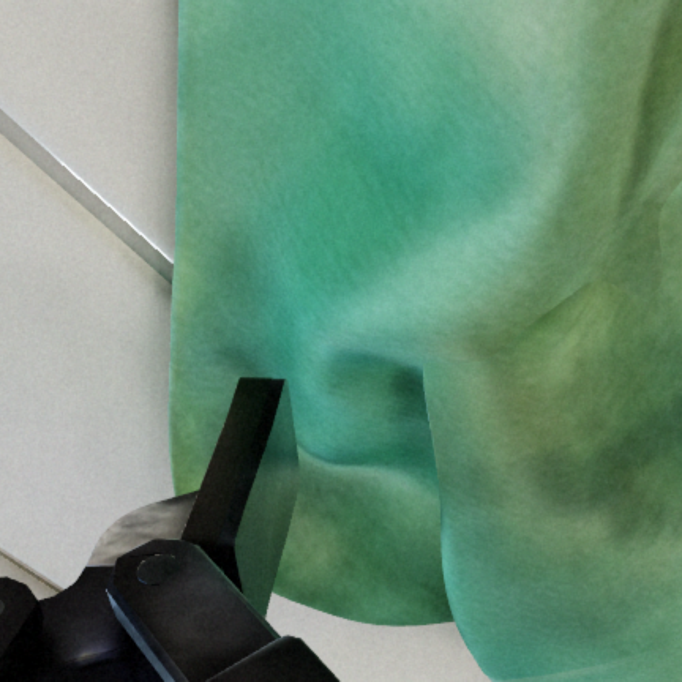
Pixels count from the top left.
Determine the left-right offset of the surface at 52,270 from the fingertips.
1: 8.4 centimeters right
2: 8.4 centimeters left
2: 8.4 centimeters left
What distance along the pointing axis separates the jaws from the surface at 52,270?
0.8 centimeters
